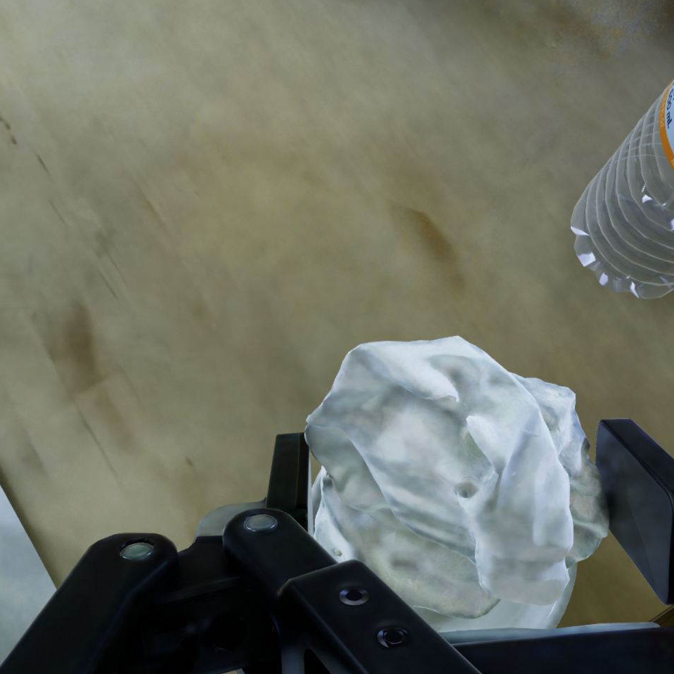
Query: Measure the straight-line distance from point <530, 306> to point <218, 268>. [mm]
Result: 143 millimetres
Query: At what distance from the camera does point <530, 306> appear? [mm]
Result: 357 millimetres
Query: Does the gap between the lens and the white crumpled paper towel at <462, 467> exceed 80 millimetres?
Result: Yes
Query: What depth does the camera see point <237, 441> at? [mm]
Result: 338 millimetres
